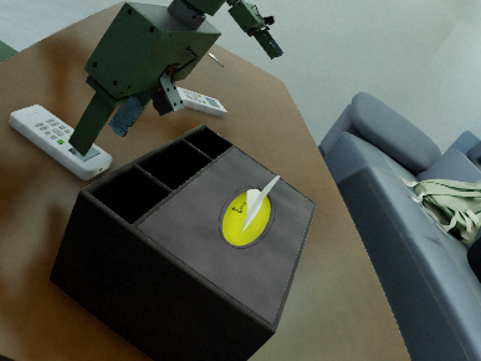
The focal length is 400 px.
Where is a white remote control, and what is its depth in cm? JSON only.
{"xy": [56, 140], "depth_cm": 42.5}
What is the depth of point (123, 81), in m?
0.307
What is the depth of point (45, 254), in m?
0.322
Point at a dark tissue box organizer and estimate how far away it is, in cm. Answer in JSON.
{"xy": [173, 254], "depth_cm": 26.1}
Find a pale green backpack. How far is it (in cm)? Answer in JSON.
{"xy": [453, 202], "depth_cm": 145.5}
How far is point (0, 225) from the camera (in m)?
0.314
